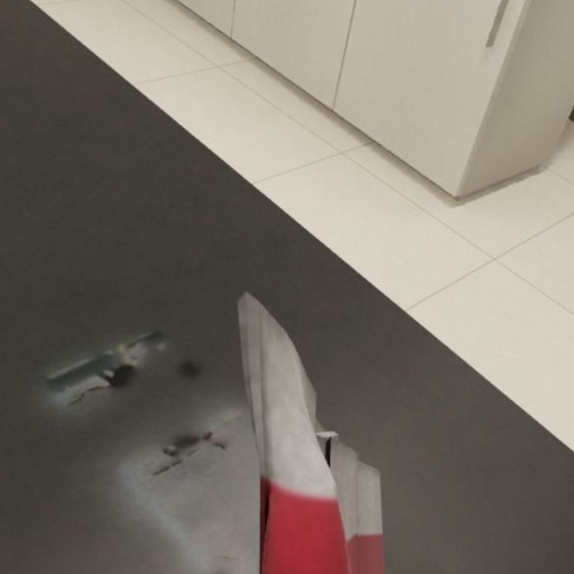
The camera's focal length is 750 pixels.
Which one is more in the foreground, the spot at pixel (255, 255) or the spot at pixel (285, 452)?
The spot at pixel (285, 452)
I'm wondering how far the spot at pixel (329, 428) is from the spot at pixel (285, 452). [centimeters] A rough figure will do.
43 cm
Which is at a greater distance from the camera, the spot at pixel (525, 383) or the spot at pixel (125, 293)?
The spot at pixel (525, 383)
distance camera the spot at pixel (91, 151)
[centimeters] A rough figure will do.
77 cm
